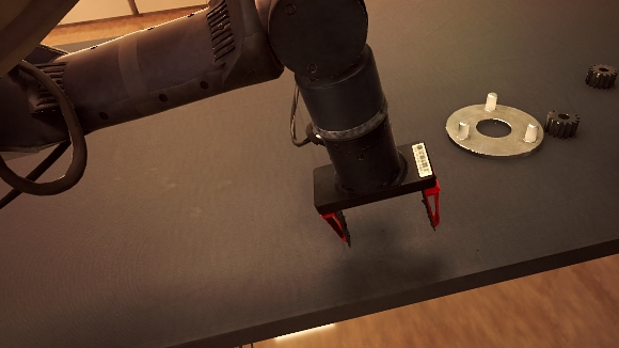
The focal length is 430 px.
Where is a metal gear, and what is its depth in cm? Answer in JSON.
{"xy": [557, 124], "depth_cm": 60.3}
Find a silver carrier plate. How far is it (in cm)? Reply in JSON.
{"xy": [519, 138], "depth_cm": 61.0}
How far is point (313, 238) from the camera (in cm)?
50.1
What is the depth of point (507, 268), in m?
0.459
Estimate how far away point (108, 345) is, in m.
0.414
